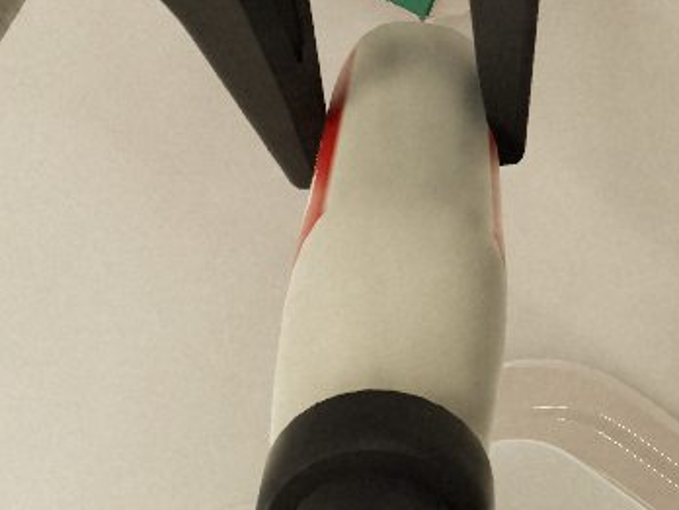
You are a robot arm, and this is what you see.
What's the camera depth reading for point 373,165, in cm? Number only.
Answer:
14.8
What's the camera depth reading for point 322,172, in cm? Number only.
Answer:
15.8
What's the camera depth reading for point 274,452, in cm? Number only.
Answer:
13.0
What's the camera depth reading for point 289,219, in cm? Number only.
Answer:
38.3
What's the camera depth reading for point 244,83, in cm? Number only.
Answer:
16.5
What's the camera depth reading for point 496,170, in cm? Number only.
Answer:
16.4
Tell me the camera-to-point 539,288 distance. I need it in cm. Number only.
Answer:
36.0
